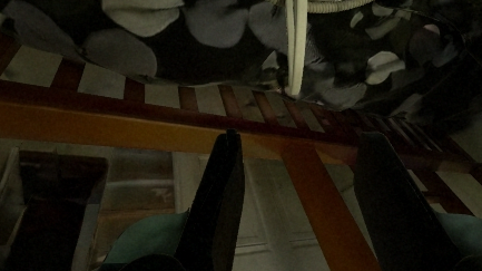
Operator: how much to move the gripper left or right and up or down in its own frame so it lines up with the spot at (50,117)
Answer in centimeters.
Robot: 31.4 centimeters left / 12.9 centimeters down.
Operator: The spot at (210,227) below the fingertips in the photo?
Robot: Yes.
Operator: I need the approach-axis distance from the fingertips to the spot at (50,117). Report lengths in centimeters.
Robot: 25.0 centimeters.
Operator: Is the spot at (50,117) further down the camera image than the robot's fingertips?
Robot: No.
